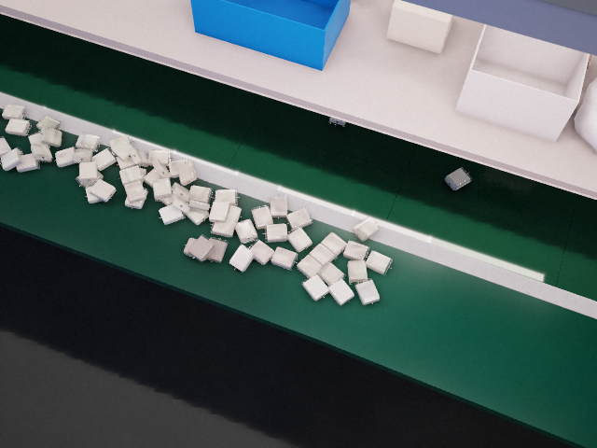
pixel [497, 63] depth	1.3 m
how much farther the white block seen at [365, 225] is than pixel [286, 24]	0.4 m
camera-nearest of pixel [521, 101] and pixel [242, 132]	Pixel [521, 101]
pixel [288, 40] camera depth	1.3 m
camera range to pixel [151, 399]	2.1 m
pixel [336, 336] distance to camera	1.5 m
